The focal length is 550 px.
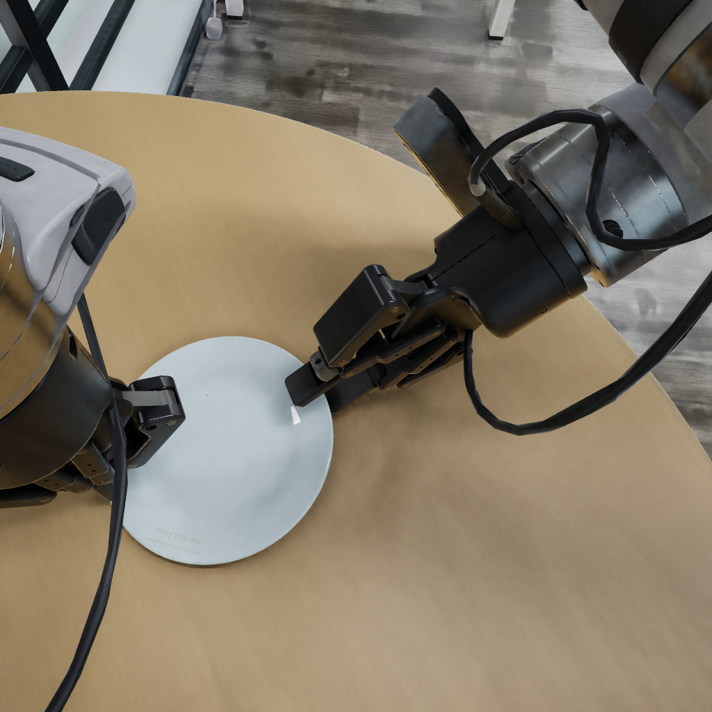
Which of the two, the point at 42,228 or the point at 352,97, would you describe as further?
the point at 352,97

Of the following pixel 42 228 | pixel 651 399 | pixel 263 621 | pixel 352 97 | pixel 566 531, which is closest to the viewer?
pixel 42 228

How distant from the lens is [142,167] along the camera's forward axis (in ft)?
1.65

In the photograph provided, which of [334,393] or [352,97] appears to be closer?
[334,393]

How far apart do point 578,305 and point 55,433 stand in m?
0.39

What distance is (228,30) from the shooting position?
185.6 cm

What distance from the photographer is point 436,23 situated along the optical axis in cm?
193.4

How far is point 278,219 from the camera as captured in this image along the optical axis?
1.583 ft

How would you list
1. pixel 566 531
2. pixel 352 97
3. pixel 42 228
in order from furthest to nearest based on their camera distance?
pixel 352 97 > pixel 566 531 > pixel 42 228

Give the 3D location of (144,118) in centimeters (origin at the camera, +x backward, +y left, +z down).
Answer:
(-53.2, 20.5, -23.0)

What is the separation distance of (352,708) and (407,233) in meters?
0.36

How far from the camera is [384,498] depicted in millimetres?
373

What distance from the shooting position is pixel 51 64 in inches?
46.18

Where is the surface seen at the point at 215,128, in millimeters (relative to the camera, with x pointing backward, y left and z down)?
(-531, 136, -220)

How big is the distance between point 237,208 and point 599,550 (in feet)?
1.28

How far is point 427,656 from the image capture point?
330 mm

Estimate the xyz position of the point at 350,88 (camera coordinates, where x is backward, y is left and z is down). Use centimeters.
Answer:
(-174.7, 1.9, -84.9)

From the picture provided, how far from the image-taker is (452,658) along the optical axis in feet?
1.08

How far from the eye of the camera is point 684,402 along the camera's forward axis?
1286mm

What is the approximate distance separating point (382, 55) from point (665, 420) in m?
1.77

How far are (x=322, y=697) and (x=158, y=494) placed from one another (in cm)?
16.0

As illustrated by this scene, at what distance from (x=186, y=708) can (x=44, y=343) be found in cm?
24.0
